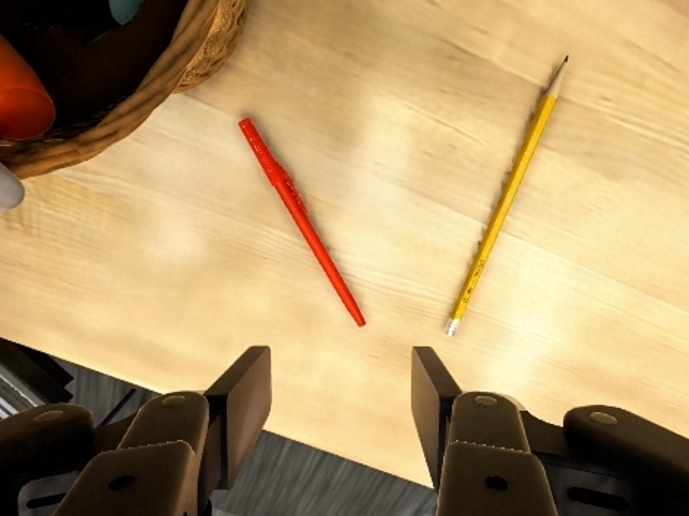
Prompt: Give me the range from the camera to the spot at pixel (123, 12). Use millimeters. Answer in a sentence.
Response: The spot at pixel (123, 12) sits 124mm from the camera.

Prompt: Looking at this photo, what's the depth of the red pen at (293, 209)? Use millimeters. Answer in a sentence.
Response: The z-distance from the camera to the red pen at (293, 209) is 230mm.

Prompt: Give me the depth of the yellow pencil at (534, 127). Use millimeters. Answer in a sentence.
Response: The yellow pencil at (534, 127) lies at roughly 201mm from the camera.

Prompt: Can you tell how far the spot at pixel (641, 322) is from the camera? Use millimeters. Answer in a sentence.
Response: The camera depth at the spot at pixel (641, 322) is 244mm.

Prompt: Report the depth value at the spot at pixel (620, 228). Use millimeters. Answer in a sentence.
Response: The camera is separated from the spot at pixel (620, 228) by 223mm.

Prompt: How far into the scene is the spot at pixel (226, 296), counting from the camera? Use millimeters. Answer in a sentence.
Response: The estimated depth of the spot at pixel (226, 296) from the camera is 269mm.

Prompt: Tell me how far it is between the yellow pencil at (534, 127) and the red pen at (293, 209). Use millimeters. Answer in a sentence.
Response: As the crow flies, the yellow pencil at (534, 127) to the red pen at (293, 209) is 145mm.

